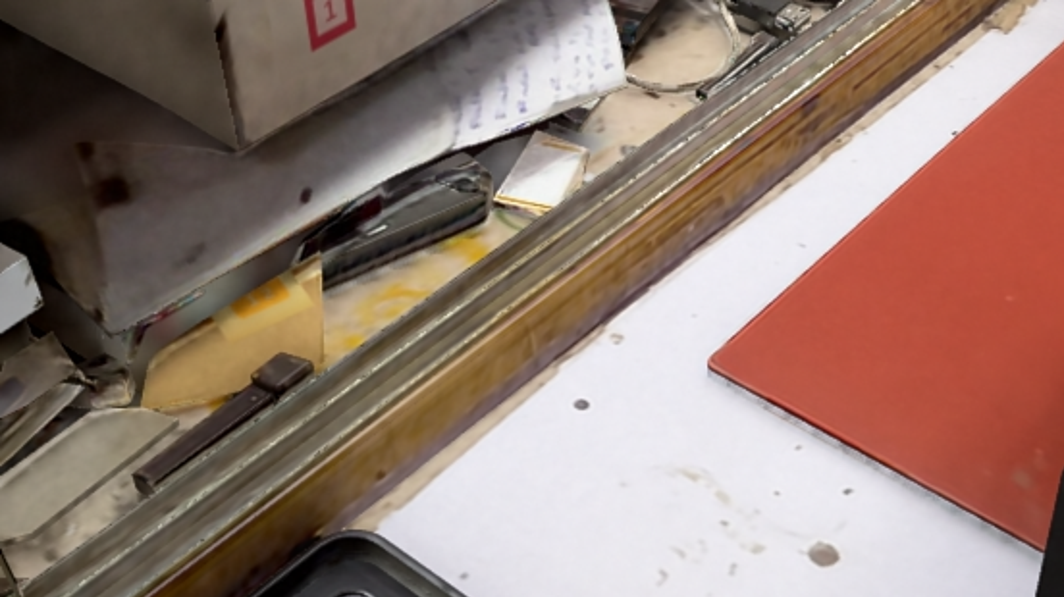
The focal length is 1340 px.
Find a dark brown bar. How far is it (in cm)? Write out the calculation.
Position in the image: (199, 440)
Edges: (133, 482), (306, 358)
Span in the image = √((306 − 133)² + (482 − 358)²) = 213 px
Actual span ≈ 5.4 cm
Depth = focal length × actual span ÷ span in the image = 1340 × 5.4 ÷ 213 = 34.0 cm
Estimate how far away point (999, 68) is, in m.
0.519
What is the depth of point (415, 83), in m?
0.396
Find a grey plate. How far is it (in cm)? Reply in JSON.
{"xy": [105, 451], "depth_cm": 34.0}
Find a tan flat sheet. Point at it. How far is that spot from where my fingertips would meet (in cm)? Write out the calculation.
Where the fingertips would meet: pixel (446, 532), depth ≈ 10.0 cm
Tan flat sheet: pixel (286, 314), depth ≈ 37.0 cm
Forward = object depth − fingertip depth = 37.0 − 10.0 = 27.0 cm
Right of the fingertips ≈ -7.8 cm
Down from the fingertips ≈ -4.6 cm
Straight-line distance = √(forward² + right² + down²) = √(27.0² + (-7.8)² + (-4.6)²) = 28.5 cm
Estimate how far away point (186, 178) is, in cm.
35.5
